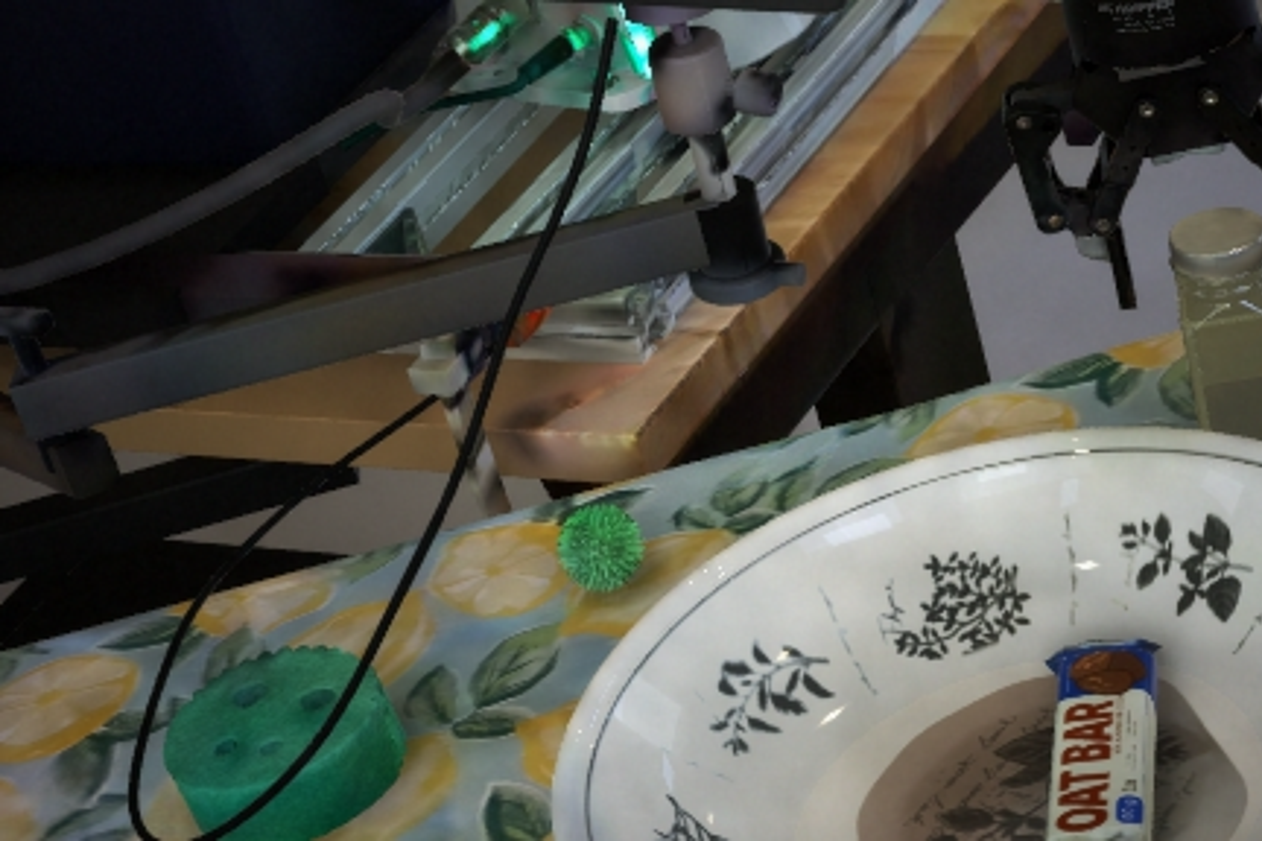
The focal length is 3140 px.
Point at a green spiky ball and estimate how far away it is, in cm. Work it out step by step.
Location: (614, 544)
Opposite edges: (563, 523), (632, 569)
Apparent size = sqrt((632 - 563)**2 + (569 - 523)**2) = 83 px
Physical size ~ 3.6 cm
Depth = focal length * physical size / apparent size = 3140 * 3.6 / 83 = 136.2 cm
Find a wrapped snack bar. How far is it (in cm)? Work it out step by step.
Location: (1111, 702)
Opposite edges: (1055, 740), (1156, 740)
Apparent size = 1156 - 1055 = 101 px
Physical size ~ 3.7 cm
Depth = focal length * physical size / apparent size = 3140 * 3.7 / 101 = 115.0 cm
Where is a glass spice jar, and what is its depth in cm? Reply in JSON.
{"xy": [1257, 360], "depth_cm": 130.4}
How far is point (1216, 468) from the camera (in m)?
1.239
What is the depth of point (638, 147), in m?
1.667
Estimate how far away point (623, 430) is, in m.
1.490
